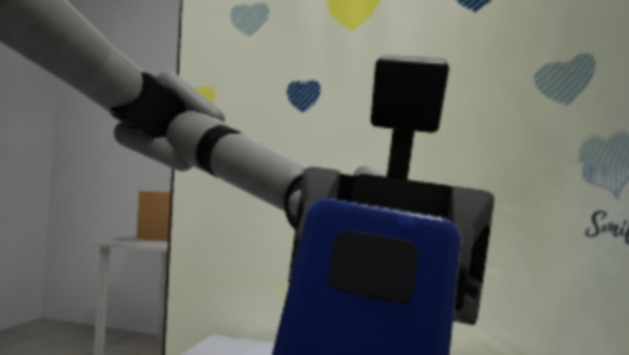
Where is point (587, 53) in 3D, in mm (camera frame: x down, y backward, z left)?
(-192, -546, -422)

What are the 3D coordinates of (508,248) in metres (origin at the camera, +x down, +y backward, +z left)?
(0.121, -0.611, -0.332)

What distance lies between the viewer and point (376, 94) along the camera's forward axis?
0.216 meters

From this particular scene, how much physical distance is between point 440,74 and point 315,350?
0.521 ft

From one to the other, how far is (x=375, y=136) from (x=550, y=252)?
354 mm

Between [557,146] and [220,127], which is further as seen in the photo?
[557,146]

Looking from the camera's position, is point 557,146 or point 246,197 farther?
point 246,197

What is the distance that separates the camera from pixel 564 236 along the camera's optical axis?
0.578 m

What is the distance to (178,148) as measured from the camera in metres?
0.458

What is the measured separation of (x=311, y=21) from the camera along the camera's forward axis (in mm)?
735

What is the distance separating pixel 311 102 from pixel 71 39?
420 mm

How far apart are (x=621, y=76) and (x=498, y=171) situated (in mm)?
212

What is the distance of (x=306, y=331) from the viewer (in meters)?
0.112

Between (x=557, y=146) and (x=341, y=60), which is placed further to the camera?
(x=341, y=60)

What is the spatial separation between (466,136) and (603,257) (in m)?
0.272

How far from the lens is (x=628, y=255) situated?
49.0 centimetres

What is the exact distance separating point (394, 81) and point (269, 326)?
635mm

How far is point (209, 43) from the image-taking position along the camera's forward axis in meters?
0.799

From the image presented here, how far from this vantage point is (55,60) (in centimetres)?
38.9

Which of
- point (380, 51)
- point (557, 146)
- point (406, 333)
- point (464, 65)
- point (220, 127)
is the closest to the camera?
point (406, 333)

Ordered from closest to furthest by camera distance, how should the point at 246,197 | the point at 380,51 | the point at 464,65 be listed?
the point at 464,65, the point at 380,51, the point at 246,197

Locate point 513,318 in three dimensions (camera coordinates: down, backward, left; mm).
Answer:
(240, -609, -340)

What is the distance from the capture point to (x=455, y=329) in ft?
2.101
